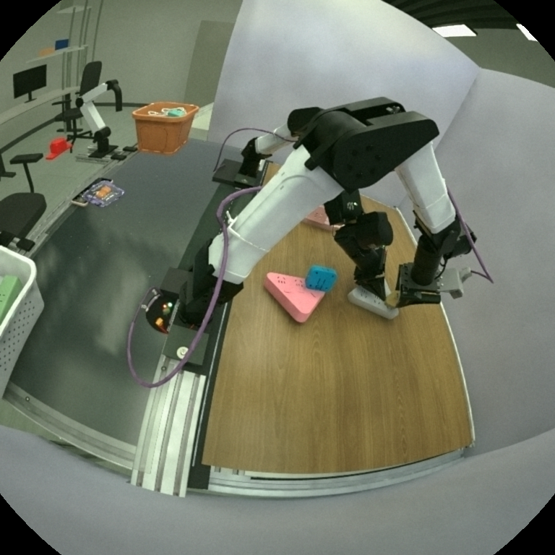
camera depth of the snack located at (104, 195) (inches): 21.6
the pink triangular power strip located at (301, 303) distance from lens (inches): 19.8
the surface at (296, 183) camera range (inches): 9.3
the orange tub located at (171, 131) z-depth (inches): 29.3
